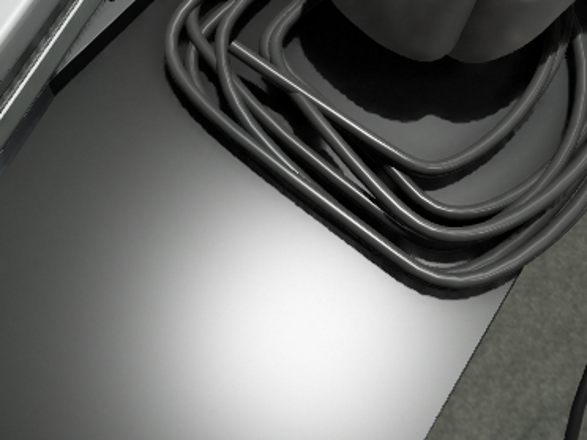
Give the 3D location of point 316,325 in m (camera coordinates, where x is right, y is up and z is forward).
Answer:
(0.008, -0.037, 0.235)

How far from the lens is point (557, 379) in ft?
3.94

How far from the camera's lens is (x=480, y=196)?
0.26 metres

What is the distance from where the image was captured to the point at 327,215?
0.801 feet

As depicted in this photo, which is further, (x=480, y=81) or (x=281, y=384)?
(x=480, y=81)

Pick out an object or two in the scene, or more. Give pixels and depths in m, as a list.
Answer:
- dark cable coil [546, 193]: 0.242 m

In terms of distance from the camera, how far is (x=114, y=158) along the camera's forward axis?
254 mm

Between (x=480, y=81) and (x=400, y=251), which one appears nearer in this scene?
(x=400, y=251)

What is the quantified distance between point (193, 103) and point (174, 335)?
8.9 centimetres

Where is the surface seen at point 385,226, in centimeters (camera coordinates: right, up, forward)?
(3.4, -0.2, 24.4)

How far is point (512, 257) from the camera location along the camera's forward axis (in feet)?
0.78

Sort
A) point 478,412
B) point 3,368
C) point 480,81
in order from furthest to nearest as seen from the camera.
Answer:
point 478,412 > point 480,81 > point 3,368

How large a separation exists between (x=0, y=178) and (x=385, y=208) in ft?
0.47

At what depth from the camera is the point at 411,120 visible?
268 millimetres

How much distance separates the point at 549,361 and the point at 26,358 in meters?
1.15

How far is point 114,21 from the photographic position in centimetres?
26.7

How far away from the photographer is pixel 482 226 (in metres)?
0.23

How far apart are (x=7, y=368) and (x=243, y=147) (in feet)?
0.36
